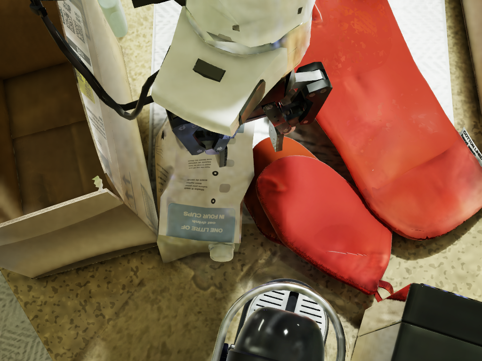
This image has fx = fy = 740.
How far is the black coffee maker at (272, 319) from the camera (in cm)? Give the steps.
True size ≈ 10.4 cm
Endpoints: (222, 319), (340, 319)
Size in pixels = 340 − 222 = 118 px
Distance = focal length × true size / size in pixels = 740 × 10.4 / 118 = 65.2 cm
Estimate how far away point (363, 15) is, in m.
0.85
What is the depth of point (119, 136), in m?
0.73
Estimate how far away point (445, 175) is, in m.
0.84
